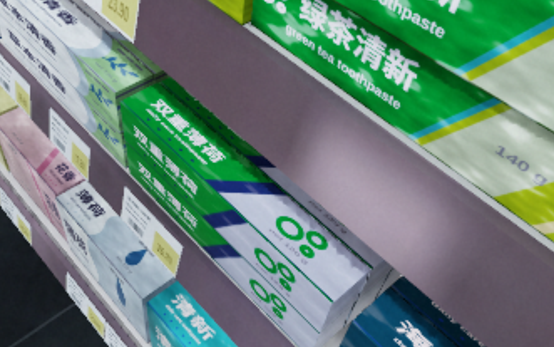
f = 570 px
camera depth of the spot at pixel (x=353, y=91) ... 0.256 metres
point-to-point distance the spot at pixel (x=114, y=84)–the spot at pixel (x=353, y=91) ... 0.260 metres
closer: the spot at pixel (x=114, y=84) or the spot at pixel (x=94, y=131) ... The spot at pixel (x=114, y=84)
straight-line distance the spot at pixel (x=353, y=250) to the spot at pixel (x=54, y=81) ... 0.347 metres
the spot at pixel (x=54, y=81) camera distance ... 0.547 metres
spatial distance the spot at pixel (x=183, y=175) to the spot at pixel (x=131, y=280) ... 0.212 metres
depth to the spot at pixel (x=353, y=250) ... 0.383 metres
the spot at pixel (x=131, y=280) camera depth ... 0.587 metres
